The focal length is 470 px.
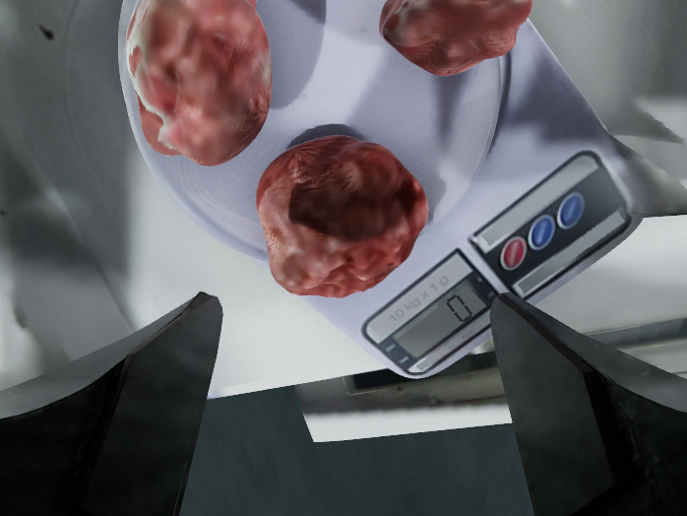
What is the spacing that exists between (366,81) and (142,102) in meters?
0.08

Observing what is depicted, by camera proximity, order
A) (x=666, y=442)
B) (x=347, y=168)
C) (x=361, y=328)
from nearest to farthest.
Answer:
(x=666, y=442)
(x=347, y=168)
(x=361, y=328)

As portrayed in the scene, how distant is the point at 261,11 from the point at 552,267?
17.4 centimetres

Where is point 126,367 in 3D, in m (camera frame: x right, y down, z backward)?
(-0.044, 0.022, -0.096)

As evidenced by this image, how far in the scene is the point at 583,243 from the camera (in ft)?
0.75

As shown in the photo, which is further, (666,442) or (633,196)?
(633,196)

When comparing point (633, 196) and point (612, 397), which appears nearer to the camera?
point (612, 397)

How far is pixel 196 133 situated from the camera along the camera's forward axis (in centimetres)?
15.3

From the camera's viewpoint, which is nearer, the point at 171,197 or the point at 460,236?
the point at 171,197

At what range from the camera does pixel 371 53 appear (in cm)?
17.7

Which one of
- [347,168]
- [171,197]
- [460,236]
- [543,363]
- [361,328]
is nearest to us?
[543,363]

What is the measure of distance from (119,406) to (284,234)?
102mm

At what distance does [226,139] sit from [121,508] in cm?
10.7

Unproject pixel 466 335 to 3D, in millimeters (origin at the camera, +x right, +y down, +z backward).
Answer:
(65, 41, -249)

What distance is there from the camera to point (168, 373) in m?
0.11

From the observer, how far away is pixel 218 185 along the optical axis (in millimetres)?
197

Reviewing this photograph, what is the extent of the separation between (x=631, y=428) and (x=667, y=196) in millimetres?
184

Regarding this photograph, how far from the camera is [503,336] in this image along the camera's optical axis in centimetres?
13.8

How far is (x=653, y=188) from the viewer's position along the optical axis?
0.709 feet

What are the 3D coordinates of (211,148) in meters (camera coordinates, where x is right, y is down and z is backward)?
(-0.043, -0.036, -0.156)

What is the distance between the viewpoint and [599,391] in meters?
0.09

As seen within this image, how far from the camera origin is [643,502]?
7.6 centimetres
